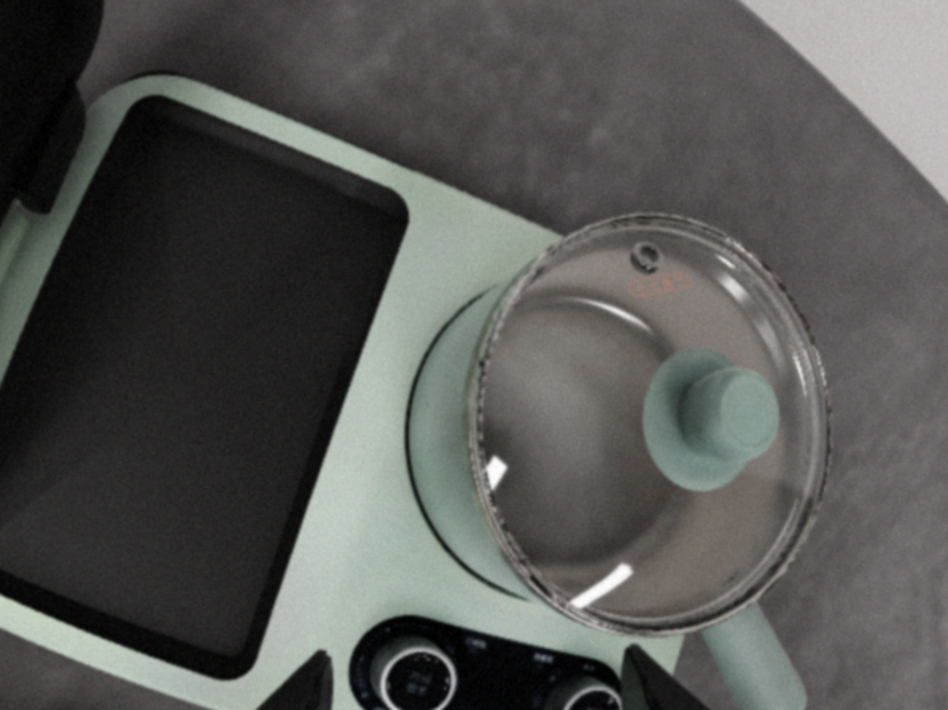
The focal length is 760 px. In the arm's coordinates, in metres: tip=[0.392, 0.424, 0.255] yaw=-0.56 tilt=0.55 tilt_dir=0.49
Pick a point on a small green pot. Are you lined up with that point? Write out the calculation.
Small green pot: at (430, 424)
Spot straight below the gripper: (339, 562)
Gap right in the image ≈ 0.029 m
Gap up in the image ≈ 0.059 m
Image right, in the arm's axes = (cos(yaw), sin(yaw)) = (cos(-0.56), sin(-0.56)) = (0.847, -0.531)
Image up, in the arm's axes = (-sin(yaw), cos(yaw)) = (0.531, 0.847)
Move = gap right × image right + gap up × image up = 0.029 × (0.847, -0.531) + 0.059 × (0.531, 0.847) = (0.056, 0.035) m
New position = tip + move = (0.392, 0.424) + (0.056, 0.035) = (0.448, 0.459) m
Length of the move = √(0.056² + 0.035²) = 0.066 m
Lined up (within 0.02 m)? 0.066 ≥ 0.02, so no
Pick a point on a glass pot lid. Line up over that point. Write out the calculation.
Glass pot lid: at (620, 496)
Spot straight below the gripper: (339, 562)
Gap right in the image ≈ 0.075 m
Gap up in the image ≈ 0.031 m
Image right, in the arm's axes = (cos(yaw), sin(yaw)) = (cos(-0.56), sin(-0.56)) = (0.847, -0.531)
Image up, in the arm's axes = (-sin(yaw), cos(yaw)) = (0.531, 0.847)
Move = gap right × image right + gap up × image up = 0.075 × (0.847, -0.531) + 0.031 × (0.531, 0.847) = (0.080, -0.014) m
New position = tip + move = (0.392, 0.424) + (0.080, -0.014) = (0.472, 0.410) m
Length of the move = √(0.080² + (-0.014)²) = 0.081 m
Lined up before the move (within 0.02 m)? 0.081 ≥ 0.02, so no
